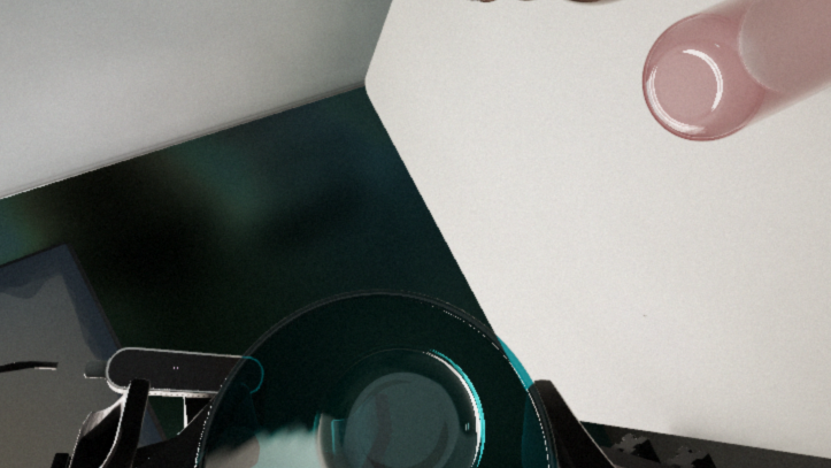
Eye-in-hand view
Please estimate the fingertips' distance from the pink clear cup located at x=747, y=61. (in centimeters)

21.7

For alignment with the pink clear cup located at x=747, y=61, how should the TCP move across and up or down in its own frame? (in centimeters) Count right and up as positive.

15.2, 6.7

